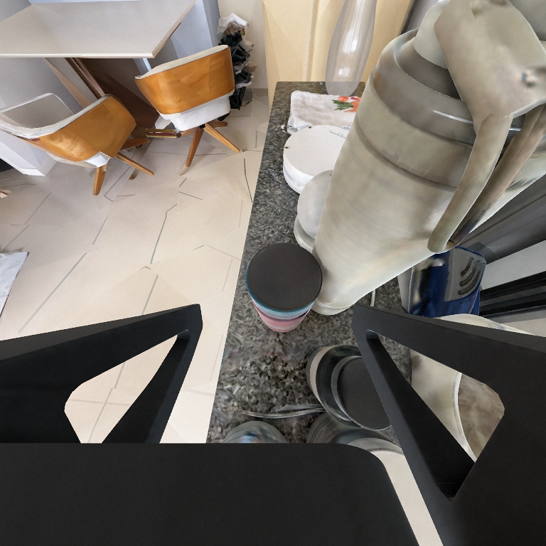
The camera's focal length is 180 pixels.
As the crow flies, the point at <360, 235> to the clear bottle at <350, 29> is 23.3 inches.
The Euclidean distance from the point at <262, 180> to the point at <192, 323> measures 14.7 inches.
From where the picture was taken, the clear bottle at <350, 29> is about 15.4 inches away.
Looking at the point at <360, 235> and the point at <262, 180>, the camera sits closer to the point at <360, 235>.
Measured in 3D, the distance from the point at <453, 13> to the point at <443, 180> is 1.5 inches.
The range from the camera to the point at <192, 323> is 3.4 inches.
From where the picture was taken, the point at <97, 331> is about 1.7 inches away.
